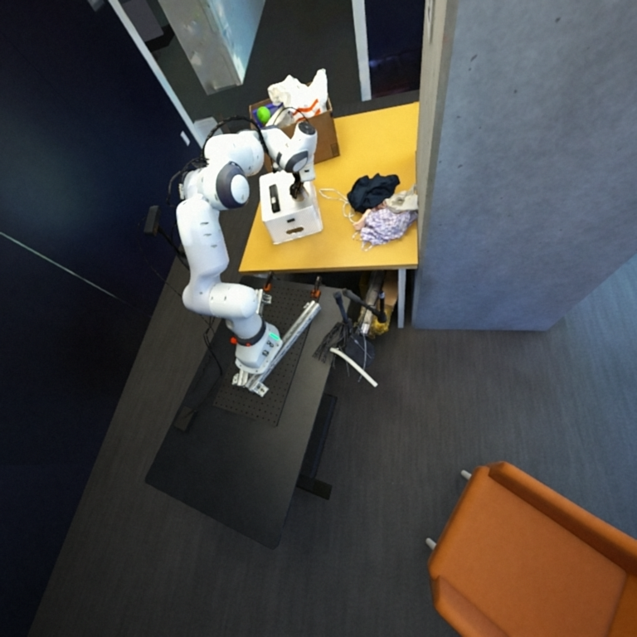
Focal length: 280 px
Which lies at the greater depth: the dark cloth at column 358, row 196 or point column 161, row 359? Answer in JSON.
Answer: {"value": "point column 161, row 359"}
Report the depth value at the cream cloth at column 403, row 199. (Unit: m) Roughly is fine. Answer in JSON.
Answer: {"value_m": 1.3}
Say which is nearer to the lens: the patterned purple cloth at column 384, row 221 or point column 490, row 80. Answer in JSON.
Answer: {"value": "point column 490, row 80"}
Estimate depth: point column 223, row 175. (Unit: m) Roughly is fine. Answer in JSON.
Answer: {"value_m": 0.7}
